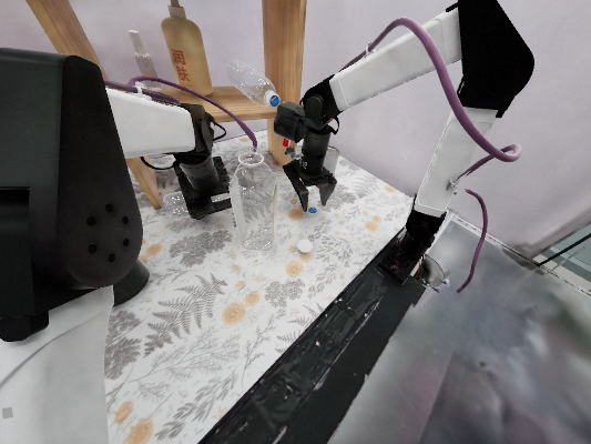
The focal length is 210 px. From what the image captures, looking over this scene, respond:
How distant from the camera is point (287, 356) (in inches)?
14.11

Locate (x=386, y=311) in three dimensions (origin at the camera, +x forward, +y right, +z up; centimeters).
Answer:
(40.9, 19.8, -18.9)

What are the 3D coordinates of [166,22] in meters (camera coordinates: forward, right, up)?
(0.451, -0.249, 0.401)

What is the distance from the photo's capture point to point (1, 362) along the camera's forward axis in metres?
0.111

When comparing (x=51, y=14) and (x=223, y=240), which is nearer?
(x=51, y=14)

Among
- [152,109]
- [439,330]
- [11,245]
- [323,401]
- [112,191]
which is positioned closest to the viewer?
[11,245]

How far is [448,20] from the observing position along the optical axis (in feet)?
0.725

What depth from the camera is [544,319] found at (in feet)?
1.321

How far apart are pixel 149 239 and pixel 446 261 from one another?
2.414 ft

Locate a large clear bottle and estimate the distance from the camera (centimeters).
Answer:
(251,222), 41.6 centimeters

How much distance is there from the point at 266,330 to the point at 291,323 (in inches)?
1.78

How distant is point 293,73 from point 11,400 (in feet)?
1.947

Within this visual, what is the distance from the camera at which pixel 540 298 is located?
1.431 ft

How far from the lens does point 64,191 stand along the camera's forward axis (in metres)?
0.111

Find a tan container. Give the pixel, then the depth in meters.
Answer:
(193, 77), 0.512 meters

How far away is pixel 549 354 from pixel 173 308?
0.752 meters

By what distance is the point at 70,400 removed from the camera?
13.5cm

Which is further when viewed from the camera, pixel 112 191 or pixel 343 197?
pixel 343 197

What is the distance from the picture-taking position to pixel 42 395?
120mm
